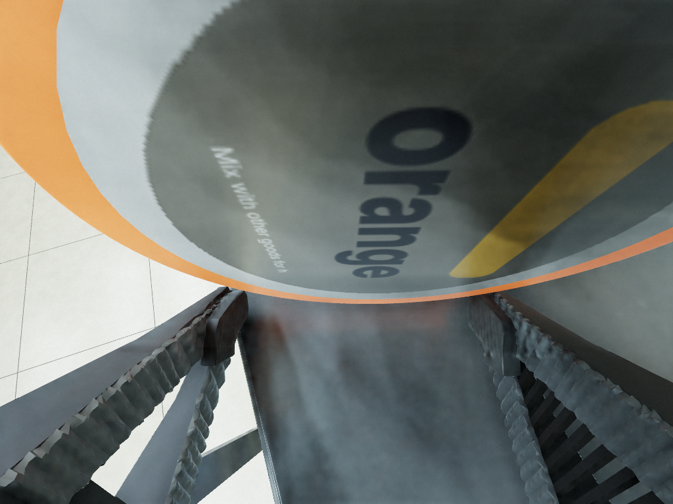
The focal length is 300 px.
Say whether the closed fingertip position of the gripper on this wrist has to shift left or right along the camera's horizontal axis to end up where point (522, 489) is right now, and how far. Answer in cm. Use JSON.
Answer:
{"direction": "right", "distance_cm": 5.0}

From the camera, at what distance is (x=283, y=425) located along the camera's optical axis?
9.8cm

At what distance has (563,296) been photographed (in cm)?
11.4

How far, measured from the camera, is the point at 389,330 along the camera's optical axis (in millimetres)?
110

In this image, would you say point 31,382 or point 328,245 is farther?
point 31,382

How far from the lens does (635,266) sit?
0.387 ft

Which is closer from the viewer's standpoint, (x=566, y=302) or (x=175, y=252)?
(x=175, y=252)

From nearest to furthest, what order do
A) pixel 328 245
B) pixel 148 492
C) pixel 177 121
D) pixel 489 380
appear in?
pixel 177 121 < pixel 328 245 < pixel 148 492 < pixel 489 380

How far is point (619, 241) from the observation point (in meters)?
0.055

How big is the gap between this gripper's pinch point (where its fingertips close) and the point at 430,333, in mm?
30

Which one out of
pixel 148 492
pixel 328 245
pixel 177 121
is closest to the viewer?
pixel 177 121

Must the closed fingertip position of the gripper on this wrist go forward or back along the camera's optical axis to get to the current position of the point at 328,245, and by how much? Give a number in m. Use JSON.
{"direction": "back", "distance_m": 0.050}

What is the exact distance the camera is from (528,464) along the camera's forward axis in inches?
3.12

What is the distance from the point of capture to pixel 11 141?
3.2 centimetres

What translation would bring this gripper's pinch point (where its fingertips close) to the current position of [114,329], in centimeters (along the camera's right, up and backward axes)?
(-103.8, -34.0, -127.7)

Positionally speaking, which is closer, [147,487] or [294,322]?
[147,487]

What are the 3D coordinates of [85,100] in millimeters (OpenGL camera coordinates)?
(-23, 14, -27)

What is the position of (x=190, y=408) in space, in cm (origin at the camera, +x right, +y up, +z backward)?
(-4.3, -4.6, -8.8)

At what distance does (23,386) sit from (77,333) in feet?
0.895

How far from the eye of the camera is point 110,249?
5.092 feet

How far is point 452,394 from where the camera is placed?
0.101 metres

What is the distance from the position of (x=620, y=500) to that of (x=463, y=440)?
1.81 inches

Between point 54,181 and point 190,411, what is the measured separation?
75mm

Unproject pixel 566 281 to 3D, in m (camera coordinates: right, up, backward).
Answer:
(0.090, -0.011, -0.116)

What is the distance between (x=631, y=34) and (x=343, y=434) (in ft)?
0.356
